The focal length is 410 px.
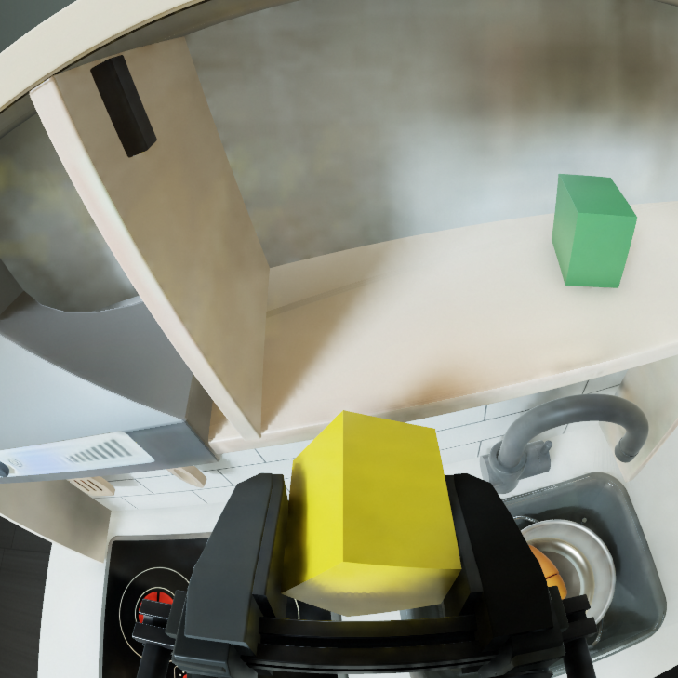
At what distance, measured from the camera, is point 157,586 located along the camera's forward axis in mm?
345

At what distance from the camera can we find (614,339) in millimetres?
133

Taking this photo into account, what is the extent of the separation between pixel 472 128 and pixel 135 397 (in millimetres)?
181

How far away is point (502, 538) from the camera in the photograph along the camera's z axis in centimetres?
7.5

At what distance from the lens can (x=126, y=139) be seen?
0.076m

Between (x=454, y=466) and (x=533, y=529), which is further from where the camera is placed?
(x=454, y=466)

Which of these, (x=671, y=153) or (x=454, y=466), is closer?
(x=671, y=153)

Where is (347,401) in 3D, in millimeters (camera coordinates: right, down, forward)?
(3, 22, 143)

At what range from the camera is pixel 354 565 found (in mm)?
68

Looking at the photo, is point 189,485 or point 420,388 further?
point 189,485

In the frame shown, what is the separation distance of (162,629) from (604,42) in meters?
0.266

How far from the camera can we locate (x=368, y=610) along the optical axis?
8.6cm

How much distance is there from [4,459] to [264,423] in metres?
0.139

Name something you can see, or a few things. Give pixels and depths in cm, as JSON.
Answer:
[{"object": "tap spout", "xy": [538, 416], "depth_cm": 26.5}, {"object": "green block", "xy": [591, 206], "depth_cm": 13.3}, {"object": "yellow block", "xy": [365, 475], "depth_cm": 8.4}]

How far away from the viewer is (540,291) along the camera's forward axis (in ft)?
0.522

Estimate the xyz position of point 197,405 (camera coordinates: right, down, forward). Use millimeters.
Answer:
(-52, 24, 141)

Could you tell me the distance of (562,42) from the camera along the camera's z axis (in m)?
0.130

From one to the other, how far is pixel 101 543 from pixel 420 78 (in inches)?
20.91
